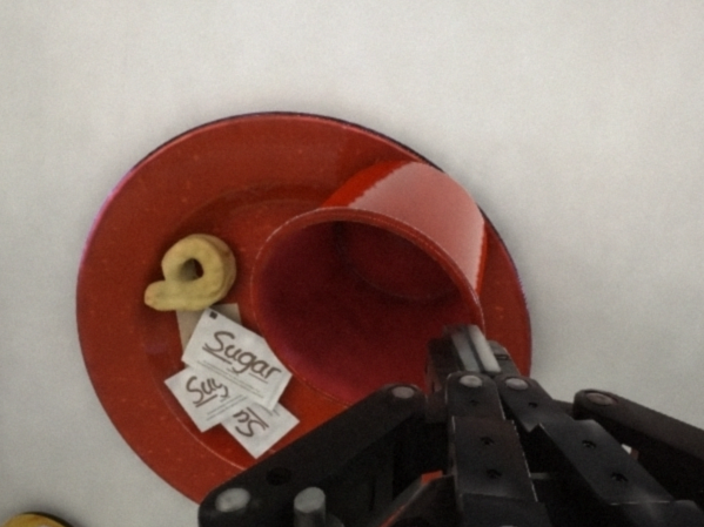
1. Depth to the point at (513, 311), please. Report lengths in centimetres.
24.6 centimetres
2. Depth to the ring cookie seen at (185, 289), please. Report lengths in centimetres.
27.2 centimetres
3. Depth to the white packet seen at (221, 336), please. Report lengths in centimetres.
28.0 centimetres
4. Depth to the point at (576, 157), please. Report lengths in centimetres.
24.0 centimetres
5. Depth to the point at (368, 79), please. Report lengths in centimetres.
24.4 centimetres
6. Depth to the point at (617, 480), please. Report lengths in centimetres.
8.4 centimetres
